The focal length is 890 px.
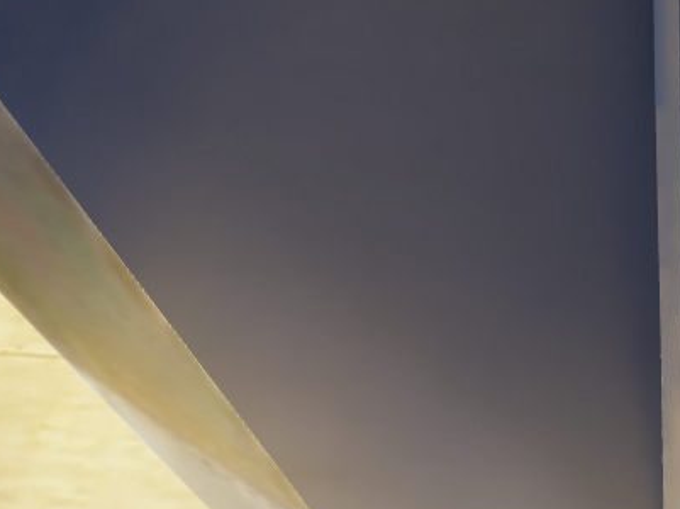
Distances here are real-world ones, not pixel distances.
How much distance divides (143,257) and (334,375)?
7.0 centimetres

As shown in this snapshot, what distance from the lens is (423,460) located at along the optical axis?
0.308 m

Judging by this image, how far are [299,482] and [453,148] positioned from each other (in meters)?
0.204

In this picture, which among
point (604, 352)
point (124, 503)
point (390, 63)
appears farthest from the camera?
point (124, 503)

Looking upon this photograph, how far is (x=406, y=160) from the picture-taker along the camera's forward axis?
0.184 metres

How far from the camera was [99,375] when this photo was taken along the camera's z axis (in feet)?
1.204

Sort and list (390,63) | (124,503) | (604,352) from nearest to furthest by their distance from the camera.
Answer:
(390,63), (604,352), (124,503)

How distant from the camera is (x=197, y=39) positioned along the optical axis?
16.7cm

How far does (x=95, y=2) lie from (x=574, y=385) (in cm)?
16.0

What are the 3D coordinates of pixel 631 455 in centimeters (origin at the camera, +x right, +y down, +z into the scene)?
(8.9, 6.1, 27.4)

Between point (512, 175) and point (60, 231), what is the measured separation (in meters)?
0.160

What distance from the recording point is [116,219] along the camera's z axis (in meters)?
0.224

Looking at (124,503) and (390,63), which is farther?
(124,503)

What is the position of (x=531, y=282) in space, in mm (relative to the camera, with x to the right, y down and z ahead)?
(45, 7, 210)

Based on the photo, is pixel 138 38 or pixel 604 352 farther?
pixel 604 352

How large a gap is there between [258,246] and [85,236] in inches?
3.35

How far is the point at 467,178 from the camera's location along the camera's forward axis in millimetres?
184

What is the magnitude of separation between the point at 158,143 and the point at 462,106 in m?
0.069

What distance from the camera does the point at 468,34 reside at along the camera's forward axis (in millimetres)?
153

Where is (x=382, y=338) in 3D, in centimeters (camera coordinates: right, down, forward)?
(1.2, 2.3, 24.6)

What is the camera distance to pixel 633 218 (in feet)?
0.603

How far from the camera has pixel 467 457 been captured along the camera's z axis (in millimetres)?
299
